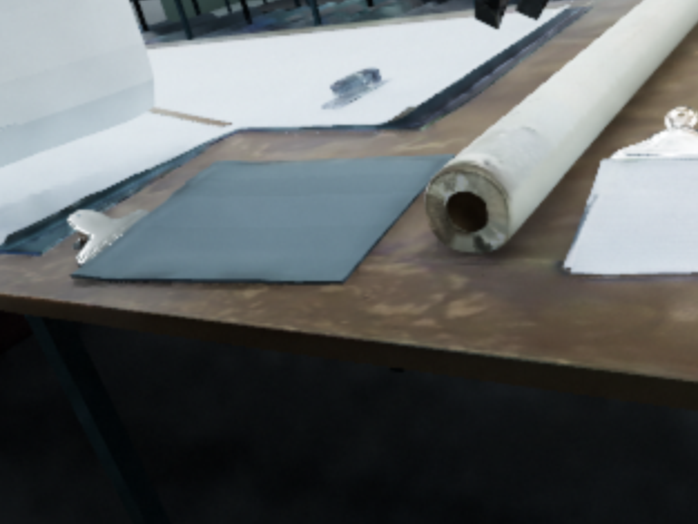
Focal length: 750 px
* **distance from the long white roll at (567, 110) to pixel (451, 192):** 0.21 m
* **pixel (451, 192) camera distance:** 0.70 m
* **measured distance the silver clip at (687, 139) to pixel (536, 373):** 0.42 m
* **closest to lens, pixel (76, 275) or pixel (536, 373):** Pixel (536, 373)
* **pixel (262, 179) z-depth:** 1.08 m
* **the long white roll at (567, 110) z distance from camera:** 0.81 m
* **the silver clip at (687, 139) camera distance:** 0.80 m
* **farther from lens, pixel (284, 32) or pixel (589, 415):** Pixel (284, 32)
